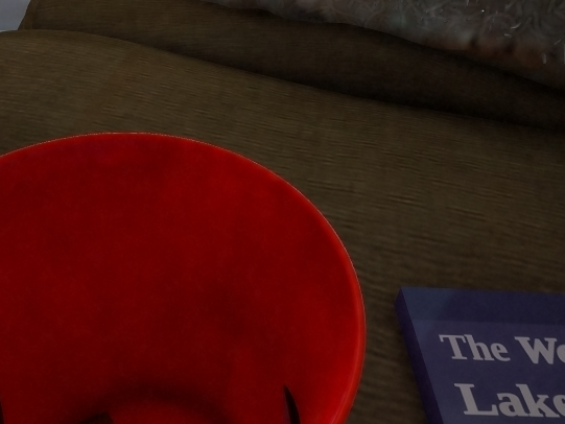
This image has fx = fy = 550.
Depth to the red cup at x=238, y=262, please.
About 0.117 metres from the camera.

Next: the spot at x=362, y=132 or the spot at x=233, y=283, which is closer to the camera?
Should be the spot at x=233, y=283.

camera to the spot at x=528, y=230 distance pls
Close to 0.248 metres.

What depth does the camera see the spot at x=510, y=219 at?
I'd estimate 0.252 metres.

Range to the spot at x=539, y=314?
Around 0.197 metres.

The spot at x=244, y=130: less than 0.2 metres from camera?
nope

